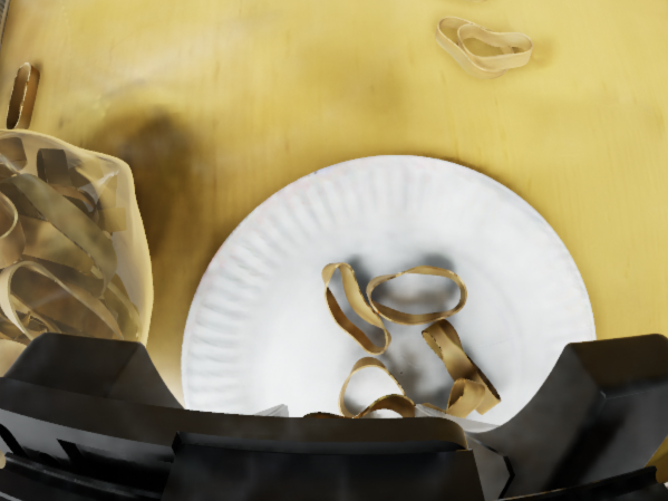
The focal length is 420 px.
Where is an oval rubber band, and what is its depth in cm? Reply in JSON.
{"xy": [393, 312], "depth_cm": 20.7}
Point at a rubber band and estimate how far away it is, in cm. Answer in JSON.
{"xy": [405, 405], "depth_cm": 15.1}
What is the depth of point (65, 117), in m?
0.23
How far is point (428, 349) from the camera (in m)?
0.21
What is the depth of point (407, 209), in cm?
21.8
